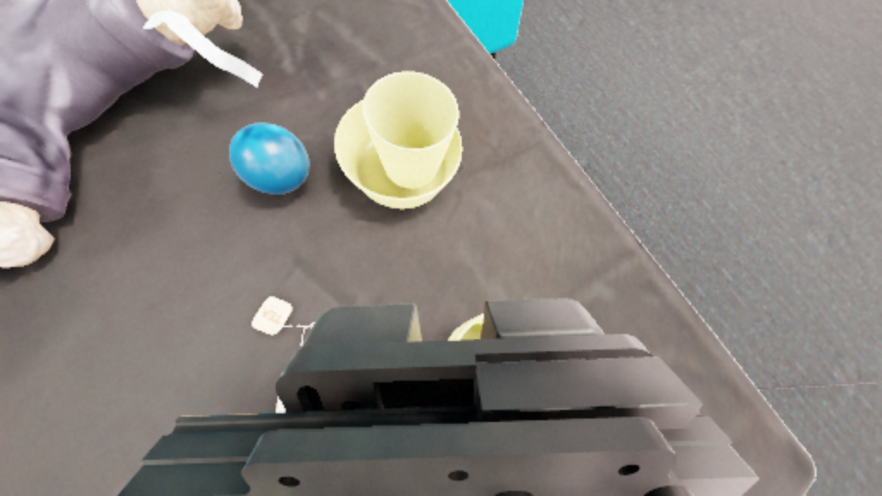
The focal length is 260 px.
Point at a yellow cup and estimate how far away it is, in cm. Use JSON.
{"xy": [422, 105], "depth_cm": 24.1}
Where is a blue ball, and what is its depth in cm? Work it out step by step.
Location: (276, 167)
Endpoints: (245, 182), (293, 134)
Apparent size = sqrt((293 - 245)**2 + (182 - 134)**2) = 68 px
Physical size ~ 5.8 cm
Depth = focal length * physical size / apparent size = 260 * 5.8 / 68 = 22.2 cm
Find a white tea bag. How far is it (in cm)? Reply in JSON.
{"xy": [278, 310], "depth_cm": 23.3}
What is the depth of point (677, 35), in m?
1.291
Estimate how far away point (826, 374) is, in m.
0.900
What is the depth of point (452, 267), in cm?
26.6
